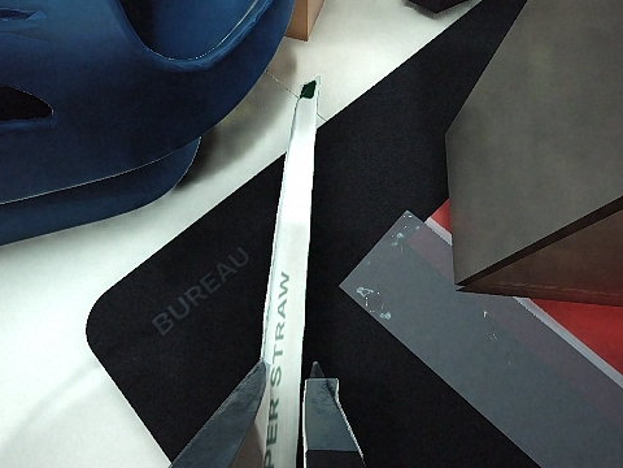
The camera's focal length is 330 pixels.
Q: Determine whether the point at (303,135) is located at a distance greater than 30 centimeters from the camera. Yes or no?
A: no
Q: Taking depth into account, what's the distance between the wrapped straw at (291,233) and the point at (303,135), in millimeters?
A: About 44 millimeters.
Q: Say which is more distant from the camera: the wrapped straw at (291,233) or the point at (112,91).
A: Looks like the wrapped straw at (291,233).
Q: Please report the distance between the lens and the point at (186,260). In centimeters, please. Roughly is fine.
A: 14 centimeters or so.
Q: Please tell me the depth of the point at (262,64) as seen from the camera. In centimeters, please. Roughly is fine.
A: Estimated at 11 centimeters.
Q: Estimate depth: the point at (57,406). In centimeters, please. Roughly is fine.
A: The camera is 12 centimeters from the point at (57,406).
